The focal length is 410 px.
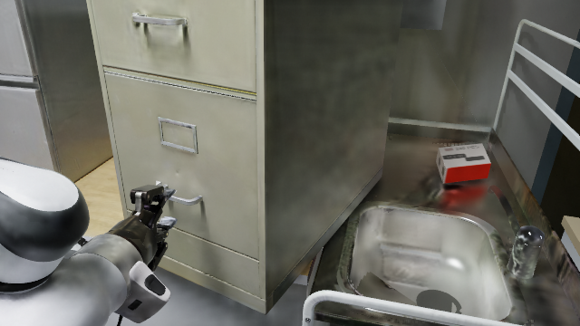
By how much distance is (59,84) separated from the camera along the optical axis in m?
1.187

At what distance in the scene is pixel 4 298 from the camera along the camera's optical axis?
42.4 centimetres

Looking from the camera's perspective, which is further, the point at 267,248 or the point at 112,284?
the point at 267,248

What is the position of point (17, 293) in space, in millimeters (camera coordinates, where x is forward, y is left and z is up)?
(437, 287, -138)

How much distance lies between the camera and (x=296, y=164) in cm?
78.0

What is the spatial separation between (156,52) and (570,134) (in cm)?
92.8

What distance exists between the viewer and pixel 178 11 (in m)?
0.648

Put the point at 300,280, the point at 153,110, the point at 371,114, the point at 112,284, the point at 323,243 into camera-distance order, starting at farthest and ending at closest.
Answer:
the point at 371,114
the point at 323,243
the point at 300,280
the point at 153,110
the point at 112,284

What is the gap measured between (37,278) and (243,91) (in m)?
0.367

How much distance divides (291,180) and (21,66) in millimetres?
823

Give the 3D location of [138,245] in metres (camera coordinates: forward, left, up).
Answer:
(0.564, 0.206, -0.113)

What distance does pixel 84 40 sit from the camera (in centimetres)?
127.1

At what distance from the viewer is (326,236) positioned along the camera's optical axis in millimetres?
1021

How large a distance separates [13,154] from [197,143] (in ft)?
2.614

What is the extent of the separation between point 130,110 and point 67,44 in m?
0.583

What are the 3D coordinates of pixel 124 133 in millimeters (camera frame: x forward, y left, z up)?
(827, 330, 59)

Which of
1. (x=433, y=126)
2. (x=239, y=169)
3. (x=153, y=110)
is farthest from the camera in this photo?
(x=433, y=126)

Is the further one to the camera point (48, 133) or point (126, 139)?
point (48, 133)

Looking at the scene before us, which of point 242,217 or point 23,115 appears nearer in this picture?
point 242,217

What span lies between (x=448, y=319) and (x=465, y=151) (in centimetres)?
82.5

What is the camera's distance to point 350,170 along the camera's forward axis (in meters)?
1.068

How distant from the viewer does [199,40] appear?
25.53 inches

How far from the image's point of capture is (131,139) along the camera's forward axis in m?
0.822
